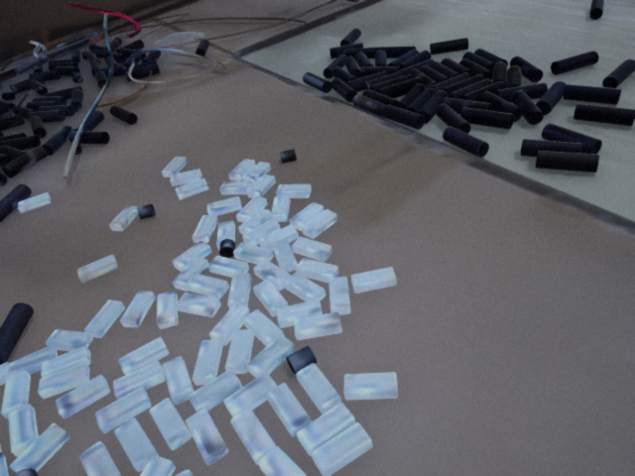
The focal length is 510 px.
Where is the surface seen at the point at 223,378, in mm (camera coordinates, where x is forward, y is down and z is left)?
(126, 35, 23)

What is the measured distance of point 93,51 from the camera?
37.2 centimetres

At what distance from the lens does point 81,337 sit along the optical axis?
0.146 m

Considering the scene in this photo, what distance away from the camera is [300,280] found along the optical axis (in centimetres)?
14.9

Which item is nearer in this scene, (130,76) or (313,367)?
(313,367)

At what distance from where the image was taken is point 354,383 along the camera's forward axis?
119mm

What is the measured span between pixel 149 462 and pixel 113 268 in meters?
0.079

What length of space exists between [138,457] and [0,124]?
252 mm

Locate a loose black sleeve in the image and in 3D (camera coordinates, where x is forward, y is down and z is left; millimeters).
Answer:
[628,66], at (221, -75, -136)

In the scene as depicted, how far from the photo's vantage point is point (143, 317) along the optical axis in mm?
151

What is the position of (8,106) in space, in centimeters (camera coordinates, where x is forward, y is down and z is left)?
(31.4, -8.2, 19.2)

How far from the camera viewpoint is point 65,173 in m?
0.223

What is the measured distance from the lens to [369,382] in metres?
0.118

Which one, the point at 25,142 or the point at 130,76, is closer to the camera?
the point at 25,142

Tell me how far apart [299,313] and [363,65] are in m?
0.177

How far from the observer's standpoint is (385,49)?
0.284 meters

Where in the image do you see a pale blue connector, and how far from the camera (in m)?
(59, 434), 0.122 m

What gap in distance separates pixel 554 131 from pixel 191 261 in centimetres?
14.1

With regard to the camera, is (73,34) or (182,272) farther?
(73,34)
